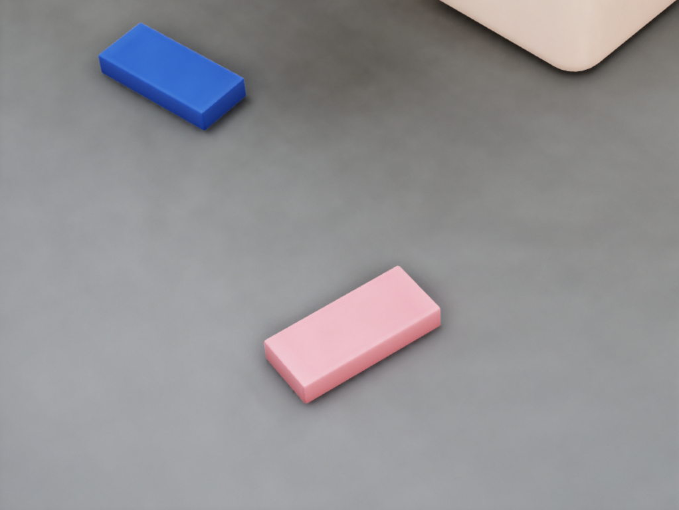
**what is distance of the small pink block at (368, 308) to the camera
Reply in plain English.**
Its depth is about 17.5 inches.

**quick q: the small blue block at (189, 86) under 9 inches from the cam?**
No

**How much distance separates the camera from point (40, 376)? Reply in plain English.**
Point (40, 376) sits about 17.5 inches away.

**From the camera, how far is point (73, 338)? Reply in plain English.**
Looks like 17.8 inches.

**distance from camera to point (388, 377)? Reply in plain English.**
It's roughly 17.2 inches from the lens.

